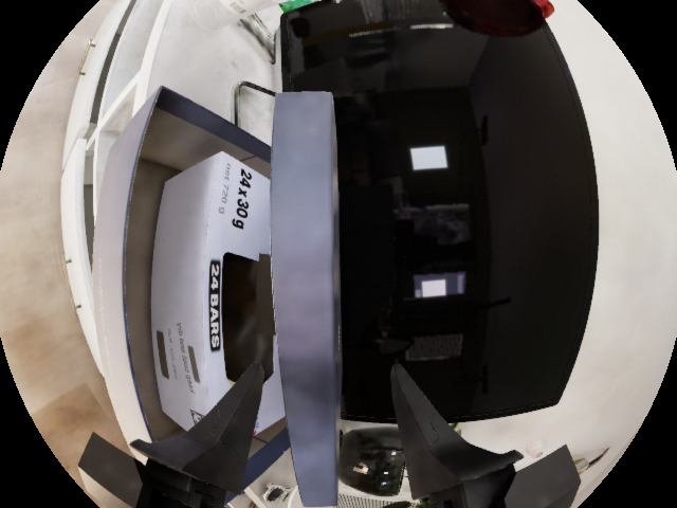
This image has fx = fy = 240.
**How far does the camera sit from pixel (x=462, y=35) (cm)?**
26.0 cm.

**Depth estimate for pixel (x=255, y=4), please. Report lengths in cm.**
18.5 cm.

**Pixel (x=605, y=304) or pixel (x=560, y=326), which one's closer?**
Pixel (x=560, y=326).

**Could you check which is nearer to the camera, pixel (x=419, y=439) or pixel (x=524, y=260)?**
Pixel (x=419, y=439).

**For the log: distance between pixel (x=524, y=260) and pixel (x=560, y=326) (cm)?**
17.2 cm.

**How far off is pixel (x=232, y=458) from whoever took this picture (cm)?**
7.0 cm.

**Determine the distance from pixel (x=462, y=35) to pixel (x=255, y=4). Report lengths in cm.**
34.8 cm.

